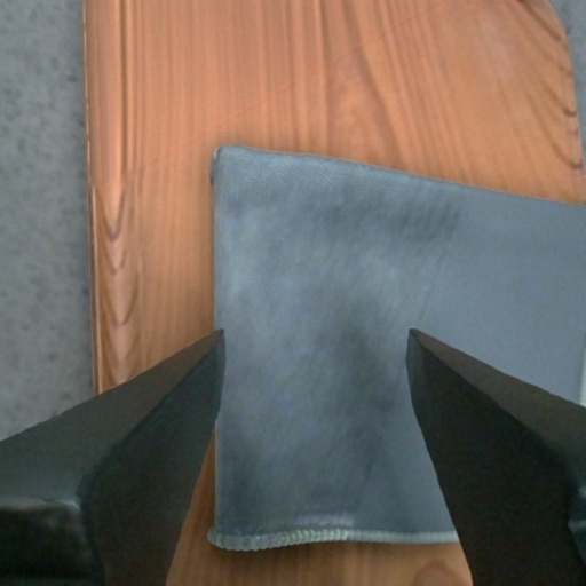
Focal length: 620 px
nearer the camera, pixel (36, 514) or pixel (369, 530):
pixel (36, 514)
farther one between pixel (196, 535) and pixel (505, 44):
pixel (505, 44)
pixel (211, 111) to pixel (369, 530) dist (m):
0.152
